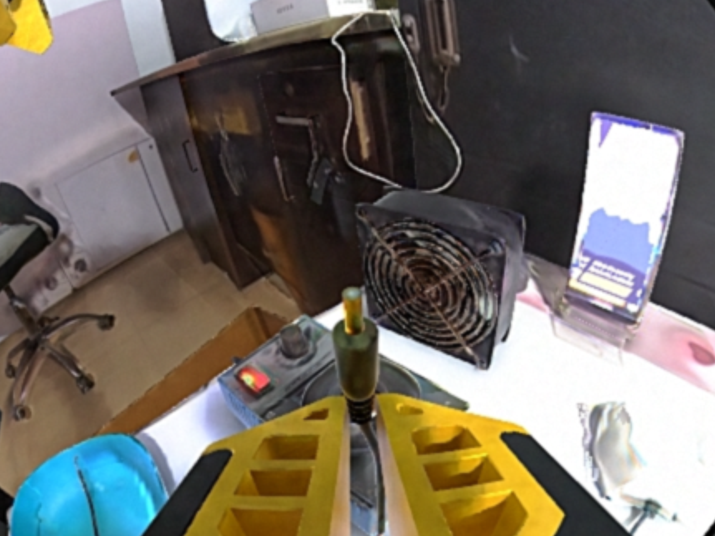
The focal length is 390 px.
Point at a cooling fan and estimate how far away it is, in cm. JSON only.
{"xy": [457, 291], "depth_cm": 26.8}
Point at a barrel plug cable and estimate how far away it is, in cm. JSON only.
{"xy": [359, 337], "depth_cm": 7.0}
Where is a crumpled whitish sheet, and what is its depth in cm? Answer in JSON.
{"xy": [642, 432], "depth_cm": 17.8}
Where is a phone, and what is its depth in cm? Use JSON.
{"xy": [647, 168], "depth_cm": 21.8}
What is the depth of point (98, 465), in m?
0.243
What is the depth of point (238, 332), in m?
0.801
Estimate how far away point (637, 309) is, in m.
0.259
